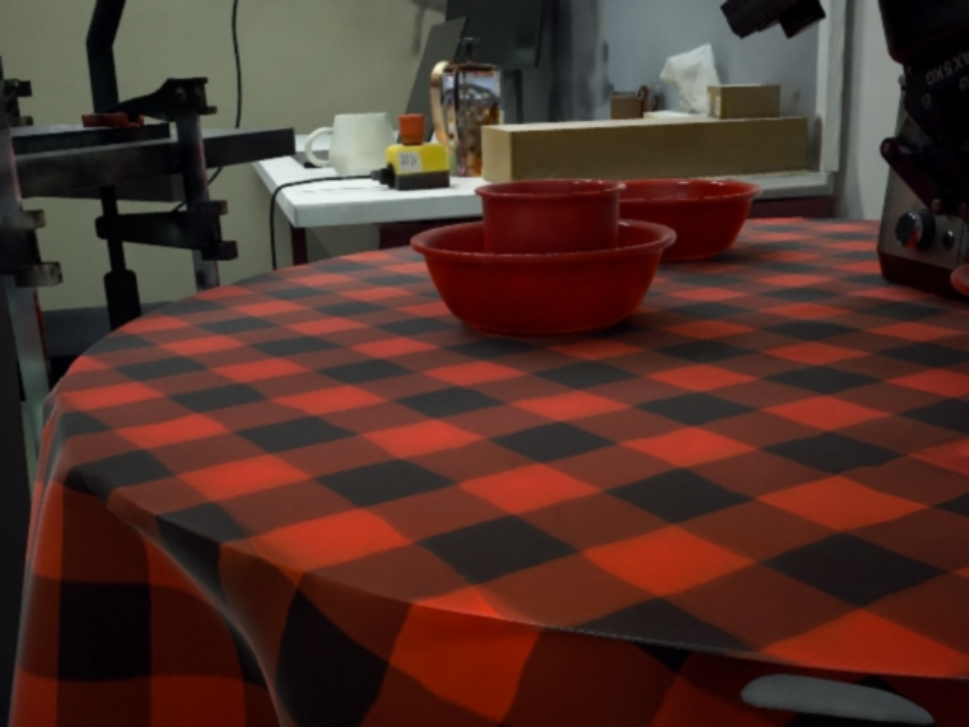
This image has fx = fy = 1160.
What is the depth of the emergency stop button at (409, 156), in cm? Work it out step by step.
Physical size ≈ 10.5 cm
Opposite edges: (409, 115), (409, 190)
Apparent size = 190 - 115 = 75 px
Distance = focal length * physical size / apparent size = 1160 * 10.5 / 75 = 162.4 cm
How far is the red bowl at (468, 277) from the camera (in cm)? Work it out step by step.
Physical size ≈ 13.1 cm
Opposite edges: (433, 280), (654, 277)
Apparent size = sqrt((654 - 433)^2 + (280 - 277)^2) = 221 px
Distance = focal length * physical size / apparent size = 1160 * 13.1 / 221 = 68.8 cm
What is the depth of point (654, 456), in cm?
47.2
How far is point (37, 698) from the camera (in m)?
0.498
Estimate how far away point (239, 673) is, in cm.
49.1
